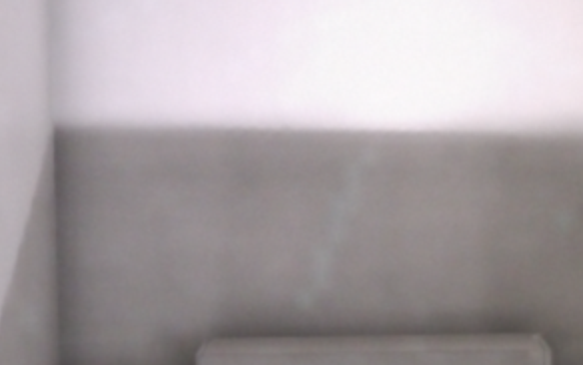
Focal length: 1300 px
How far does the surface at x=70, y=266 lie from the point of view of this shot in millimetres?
Approx. 304 mm.
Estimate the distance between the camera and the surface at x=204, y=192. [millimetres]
Approx. 301 mm.
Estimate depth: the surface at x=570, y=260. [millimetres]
Approx. 298 mm.
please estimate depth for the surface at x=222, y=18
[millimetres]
Approx. 297 mm.
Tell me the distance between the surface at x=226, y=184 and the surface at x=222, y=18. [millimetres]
Approx. 38 mm.
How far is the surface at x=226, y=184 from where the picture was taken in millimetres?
Approx. 300 mm.
